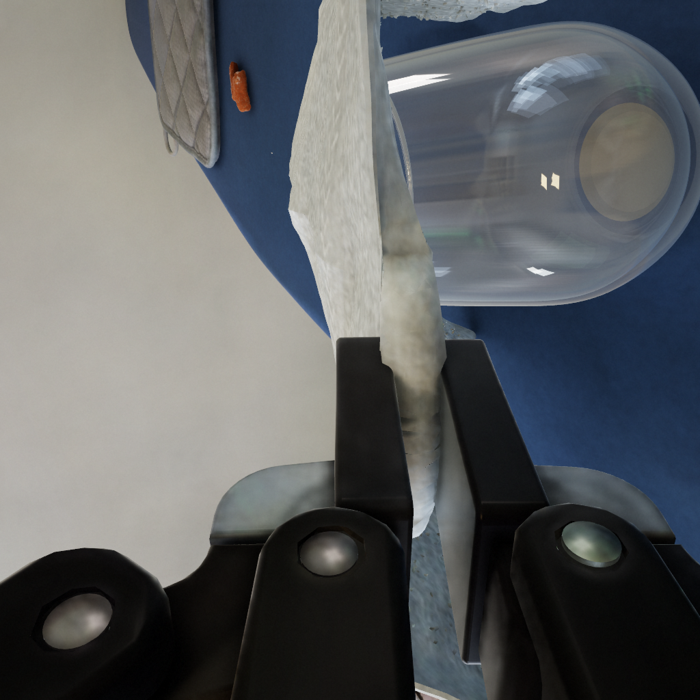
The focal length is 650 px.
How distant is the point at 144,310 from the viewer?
3.410 ft

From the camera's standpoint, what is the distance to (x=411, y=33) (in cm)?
32.3

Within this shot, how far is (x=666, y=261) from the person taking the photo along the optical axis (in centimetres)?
22.4

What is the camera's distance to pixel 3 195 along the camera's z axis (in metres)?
0.877

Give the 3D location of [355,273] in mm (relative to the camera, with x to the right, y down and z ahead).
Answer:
(1, -17, 145)

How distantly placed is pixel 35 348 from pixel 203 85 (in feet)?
1.885

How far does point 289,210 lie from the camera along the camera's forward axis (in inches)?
8.06

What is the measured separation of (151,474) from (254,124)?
2.685 ft

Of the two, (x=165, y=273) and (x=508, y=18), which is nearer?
(x=508, y=18)

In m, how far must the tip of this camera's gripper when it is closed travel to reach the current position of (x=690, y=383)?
0.169

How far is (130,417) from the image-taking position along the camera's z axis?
1110 mm

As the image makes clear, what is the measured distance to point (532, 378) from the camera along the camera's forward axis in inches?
11.69

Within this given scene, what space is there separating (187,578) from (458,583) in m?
0.030

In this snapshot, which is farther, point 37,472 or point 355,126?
point 37,472

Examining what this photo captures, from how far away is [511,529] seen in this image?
6.0cm

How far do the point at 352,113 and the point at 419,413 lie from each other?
0.216 ft

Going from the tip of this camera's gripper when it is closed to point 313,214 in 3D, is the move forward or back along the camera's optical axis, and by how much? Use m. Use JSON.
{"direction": "forward", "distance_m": 0.085}

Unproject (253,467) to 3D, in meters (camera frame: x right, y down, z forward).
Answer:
(-0.190, 0.234, 1.286)

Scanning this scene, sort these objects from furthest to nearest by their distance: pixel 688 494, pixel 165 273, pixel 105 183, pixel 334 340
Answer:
pixel 165 273, pixel 105 183, pixel 688 494, pixel 334 340

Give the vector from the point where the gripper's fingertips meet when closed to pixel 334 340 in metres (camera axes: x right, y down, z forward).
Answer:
(-0.013, -0.009, 0.070)

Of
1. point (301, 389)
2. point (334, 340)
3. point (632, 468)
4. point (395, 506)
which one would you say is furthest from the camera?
point (301, 389)

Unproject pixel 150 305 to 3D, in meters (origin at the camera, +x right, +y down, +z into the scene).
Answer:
(-0.321, -0.071, 1.041)

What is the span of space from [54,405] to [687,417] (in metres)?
1.003

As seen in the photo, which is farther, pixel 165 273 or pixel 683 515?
pixel 165 273

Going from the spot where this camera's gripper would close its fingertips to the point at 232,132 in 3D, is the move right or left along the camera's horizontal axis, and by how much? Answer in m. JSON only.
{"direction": "left", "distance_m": 0.115}

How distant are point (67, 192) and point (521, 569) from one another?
0.983 meters

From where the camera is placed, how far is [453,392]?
77mm
